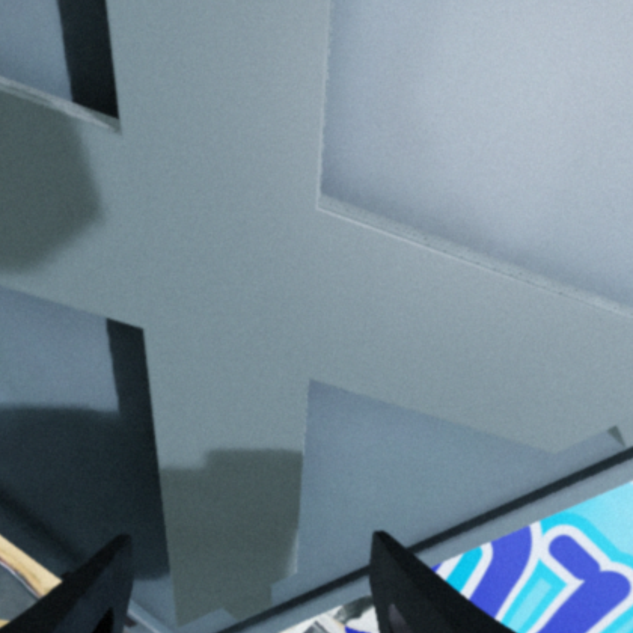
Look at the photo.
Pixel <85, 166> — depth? 6.4 cm
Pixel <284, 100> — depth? 6.5 cm
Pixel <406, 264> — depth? 7.9 cm
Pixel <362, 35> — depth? 8.9 cm
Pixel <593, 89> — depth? 10.0 cm
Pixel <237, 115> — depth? 6.5 cm
